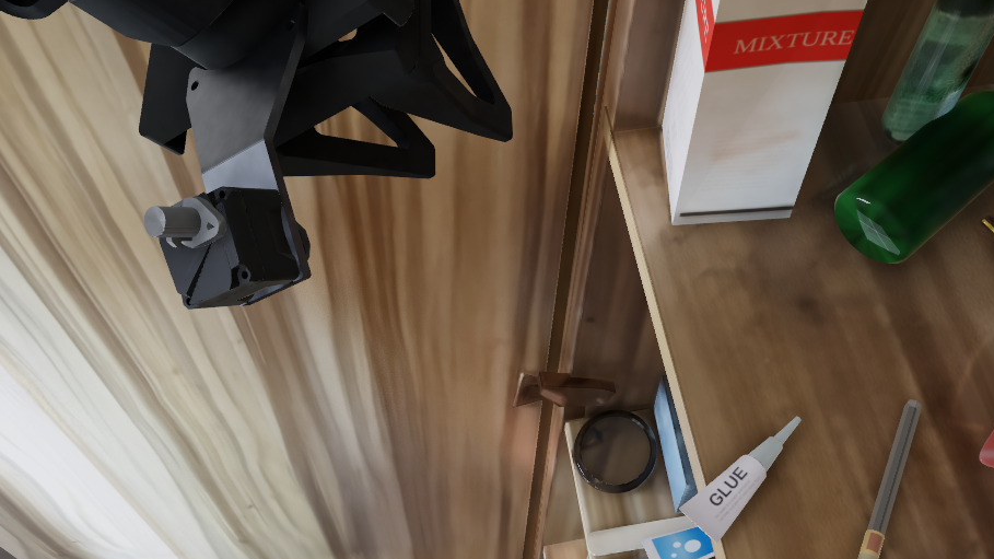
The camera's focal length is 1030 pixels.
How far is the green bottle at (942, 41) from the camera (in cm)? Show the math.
Real size: about 3.1 cm
Opposite edges: (921, 31), (979, 60)
Size in pixels = sqrt((979 - 921)^2 + (60 - 31)^2) = 65 px
Depth = focal length * real size / size in pixels = 1030 * 3.1 / 65 = 49.1 cm
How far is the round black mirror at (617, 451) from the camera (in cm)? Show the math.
Real size: about 7.2 cm
Opposite edges: (572, 451), (657, 451)
Size in pixels = 657 - 572 = 85 px
Depth = focal length * real size / size in pixels = 1030 * 7.2 / 85 = 87.2 cm
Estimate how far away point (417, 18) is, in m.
0.30
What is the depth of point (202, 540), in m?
1.09
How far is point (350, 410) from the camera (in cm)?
83.8
